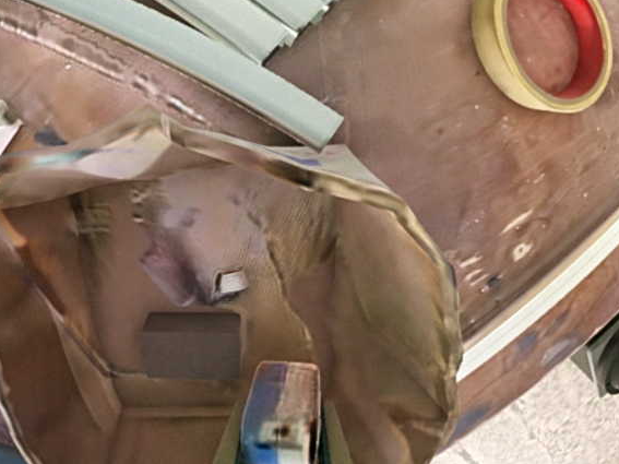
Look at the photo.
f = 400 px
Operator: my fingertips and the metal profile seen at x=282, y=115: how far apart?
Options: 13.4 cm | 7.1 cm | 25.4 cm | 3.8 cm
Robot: 13.4 cm
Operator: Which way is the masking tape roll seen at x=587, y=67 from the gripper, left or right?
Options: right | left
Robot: right
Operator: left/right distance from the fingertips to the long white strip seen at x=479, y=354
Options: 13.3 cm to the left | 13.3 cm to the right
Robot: 13.3 cm to the right
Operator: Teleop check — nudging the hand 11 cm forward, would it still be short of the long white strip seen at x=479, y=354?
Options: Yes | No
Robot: No
